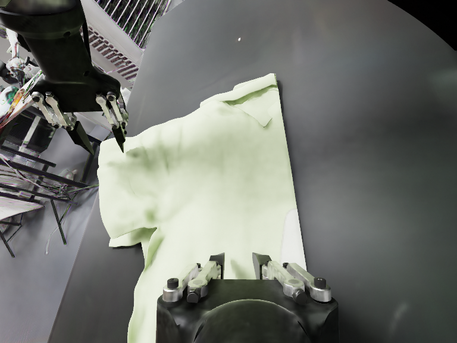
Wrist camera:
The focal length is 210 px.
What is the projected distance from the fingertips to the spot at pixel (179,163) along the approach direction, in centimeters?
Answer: Counting only the direction the gripper points, the spot at pixel (179,163) is ahead of the jaw tips by 7.8 centimeters.
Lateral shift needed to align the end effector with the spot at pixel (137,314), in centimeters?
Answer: To line the gripper up with the spot at pixel (137,314), it needs to move 12.0 centimeters to the left.
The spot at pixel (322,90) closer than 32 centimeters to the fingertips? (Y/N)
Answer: Y.
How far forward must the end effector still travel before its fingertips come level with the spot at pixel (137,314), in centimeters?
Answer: The axial distance from the jaws to the spot at pixel (137,314) is 3.4 centimeters.
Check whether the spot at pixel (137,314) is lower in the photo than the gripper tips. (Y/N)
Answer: Y.
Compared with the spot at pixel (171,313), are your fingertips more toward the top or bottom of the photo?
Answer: The fingertips are nearer the top of the photo than the spot at pixel (171,313).
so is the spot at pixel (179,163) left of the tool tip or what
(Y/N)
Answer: Y.
